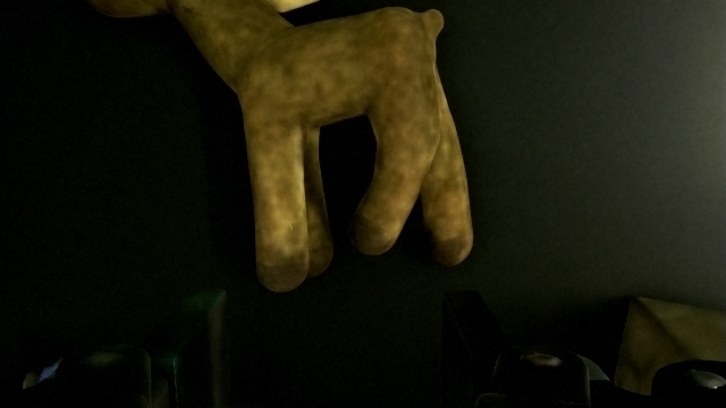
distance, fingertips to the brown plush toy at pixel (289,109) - 183 mm
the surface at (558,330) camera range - 367 mm
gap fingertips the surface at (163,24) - 270 mm
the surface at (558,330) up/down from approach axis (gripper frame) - down by 72 mm
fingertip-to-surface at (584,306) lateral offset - right by 119 mm
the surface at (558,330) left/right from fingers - right by 107 mm
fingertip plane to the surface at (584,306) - 219 mm
